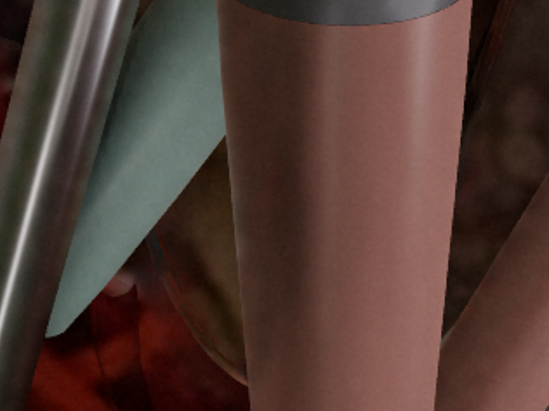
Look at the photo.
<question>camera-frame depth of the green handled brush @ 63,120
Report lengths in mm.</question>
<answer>approximately 162 mm</answer>
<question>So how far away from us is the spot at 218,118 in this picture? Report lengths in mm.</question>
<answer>approximately 182 mm</answer>
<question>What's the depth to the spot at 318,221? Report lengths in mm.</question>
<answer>approximately 98 mm</answer>
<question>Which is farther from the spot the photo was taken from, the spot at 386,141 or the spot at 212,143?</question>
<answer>the spot at 212,143</answer>
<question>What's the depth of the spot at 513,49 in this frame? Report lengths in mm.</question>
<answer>approximately 399 mm</answer>
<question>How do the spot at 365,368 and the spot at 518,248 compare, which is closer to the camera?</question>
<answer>the spot at 365,368</answer>
